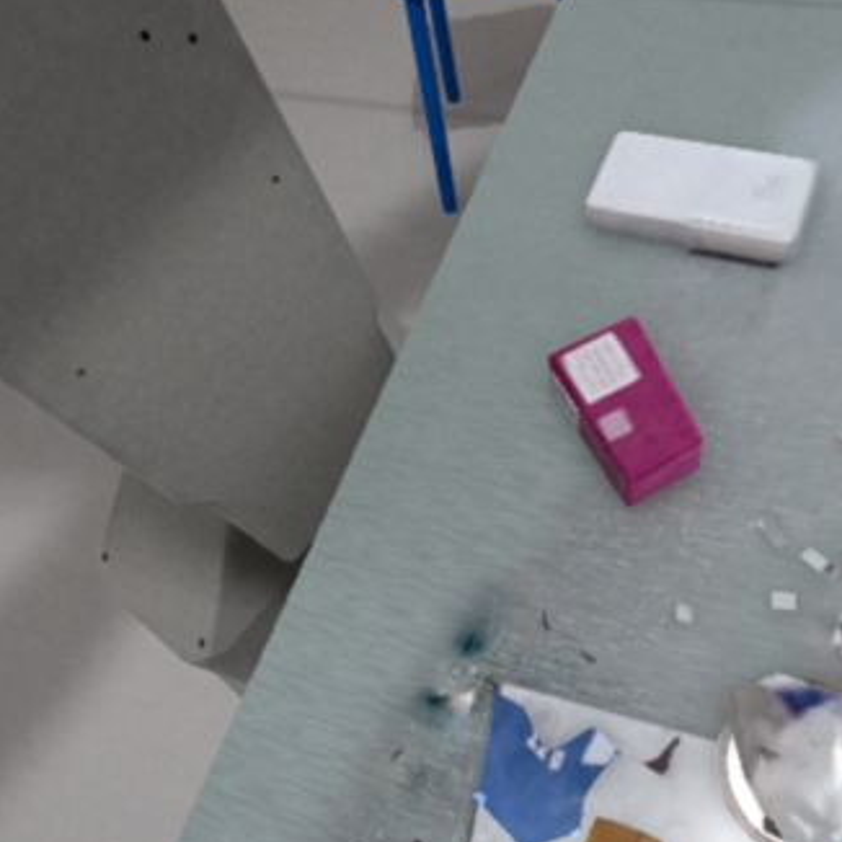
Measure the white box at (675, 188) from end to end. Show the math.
Physical span: about 13.8 cm
Edges: (599, 173), (807, 214)
Apparent span = sqrt((807 - 599)^2 + (214 - 173)^2) = 212 px
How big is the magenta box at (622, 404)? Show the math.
Physical span: about 9.8 cm
Edges: (585, 338), (667, 485)
Apparent span = sqrt((667 - 585)^2 + (485 - 338)^2) = 168 px
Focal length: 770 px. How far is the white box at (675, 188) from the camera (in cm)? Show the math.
Distance from the camera = focal length * physical span / apparent span = 770 * 13.8 / 212 = 50.1 cm
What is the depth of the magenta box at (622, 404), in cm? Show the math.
Distance from the camera = focal length * physical span / apparent span = 770 * 9.8 / 168 = 44.9 cm
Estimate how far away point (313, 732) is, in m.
0.418
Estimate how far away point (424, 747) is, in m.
0.405
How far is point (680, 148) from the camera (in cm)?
51.2
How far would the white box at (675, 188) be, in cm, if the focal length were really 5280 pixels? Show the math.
Distance from the camera = focal length * physical span / apparent span = 5280 * 13.8 / 212 = 343.7 cm
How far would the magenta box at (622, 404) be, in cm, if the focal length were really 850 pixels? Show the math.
Distance from the camera = focal length * physical span / apparent span = 850 * 9.8 / 168 = 49.6 cm
